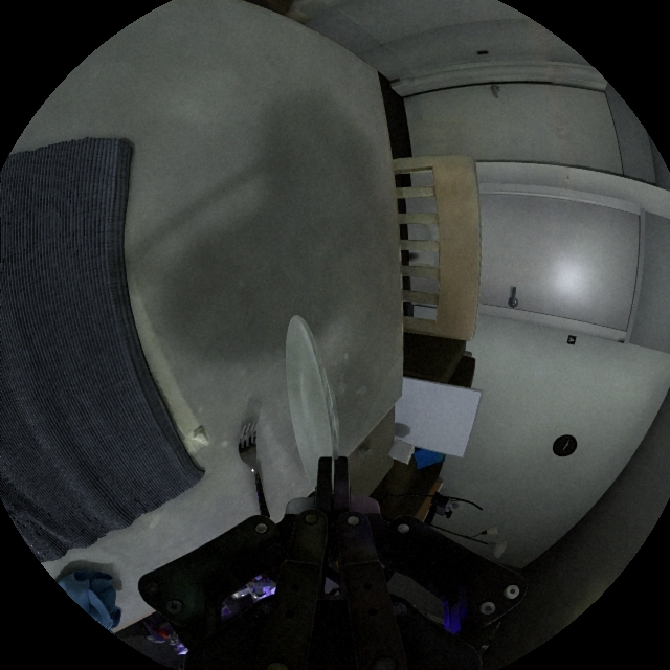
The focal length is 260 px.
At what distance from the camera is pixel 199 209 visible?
180 millimetres

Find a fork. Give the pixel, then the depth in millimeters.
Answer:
(247, 450), 263 millimeters

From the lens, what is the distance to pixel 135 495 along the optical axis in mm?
155

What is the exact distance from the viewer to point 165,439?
0.18m

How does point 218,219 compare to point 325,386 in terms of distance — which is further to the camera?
point 218,219

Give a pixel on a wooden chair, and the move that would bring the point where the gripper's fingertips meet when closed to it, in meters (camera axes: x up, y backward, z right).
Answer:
(460, 227), offset (0.307, -0.359, 0.275)

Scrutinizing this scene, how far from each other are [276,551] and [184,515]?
0.759 feet

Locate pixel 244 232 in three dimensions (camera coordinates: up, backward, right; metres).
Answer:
(0.097, -0.220, -0.086)

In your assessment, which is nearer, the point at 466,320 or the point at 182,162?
the point at 182,162

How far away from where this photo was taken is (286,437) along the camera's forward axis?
313 mm

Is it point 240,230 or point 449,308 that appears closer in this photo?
point 240,230

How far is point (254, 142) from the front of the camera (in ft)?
0.66

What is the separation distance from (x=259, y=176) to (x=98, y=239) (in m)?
0.16

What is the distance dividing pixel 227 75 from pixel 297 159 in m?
0.13

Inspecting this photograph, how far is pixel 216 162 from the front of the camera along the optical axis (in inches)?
6.99

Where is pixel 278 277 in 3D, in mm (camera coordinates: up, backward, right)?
(61, -264, -59)

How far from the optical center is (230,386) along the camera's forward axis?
0.24 metres

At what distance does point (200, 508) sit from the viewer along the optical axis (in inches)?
8.57

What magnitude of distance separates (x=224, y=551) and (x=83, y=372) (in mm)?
167
